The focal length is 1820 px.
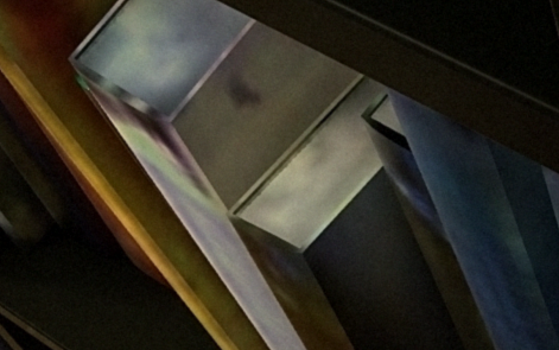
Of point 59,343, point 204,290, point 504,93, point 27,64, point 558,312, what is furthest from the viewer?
point 59,343

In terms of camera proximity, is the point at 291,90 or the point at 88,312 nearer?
the point at 291,90

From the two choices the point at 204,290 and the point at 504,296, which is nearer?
the point at 504,296

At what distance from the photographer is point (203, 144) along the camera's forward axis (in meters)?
0.411

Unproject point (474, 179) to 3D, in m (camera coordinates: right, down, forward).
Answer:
(0.034, 0.001, 0.317)

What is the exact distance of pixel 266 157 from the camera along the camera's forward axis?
431 mm

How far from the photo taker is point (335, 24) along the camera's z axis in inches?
9.19

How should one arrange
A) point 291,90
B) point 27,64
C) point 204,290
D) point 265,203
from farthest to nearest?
point 204,290
point 27,64
point 291,90
point 265,203

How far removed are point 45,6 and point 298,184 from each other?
0.314 ft

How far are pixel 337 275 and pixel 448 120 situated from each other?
0.346 ft

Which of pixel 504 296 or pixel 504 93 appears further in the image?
pixel 504 296

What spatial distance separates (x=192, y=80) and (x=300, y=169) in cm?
3.1

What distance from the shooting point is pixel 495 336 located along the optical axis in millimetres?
381

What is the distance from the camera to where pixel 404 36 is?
224 millimetres

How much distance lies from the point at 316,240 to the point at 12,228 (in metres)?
0.282

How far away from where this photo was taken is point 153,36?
0.412 metres

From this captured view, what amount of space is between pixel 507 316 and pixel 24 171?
0.945ft

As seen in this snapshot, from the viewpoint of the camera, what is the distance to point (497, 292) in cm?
35.7

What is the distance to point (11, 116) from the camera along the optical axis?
57.1cm

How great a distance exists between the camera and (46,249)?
0.662 metres

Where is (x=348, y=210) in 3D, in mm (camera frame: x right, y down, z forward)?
(15, 8, 394)

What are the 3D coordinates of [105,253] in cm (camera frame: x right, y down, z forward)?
(-6.2, 2.8, 64.8)

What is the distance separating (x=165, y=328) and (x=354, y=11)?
0.412m
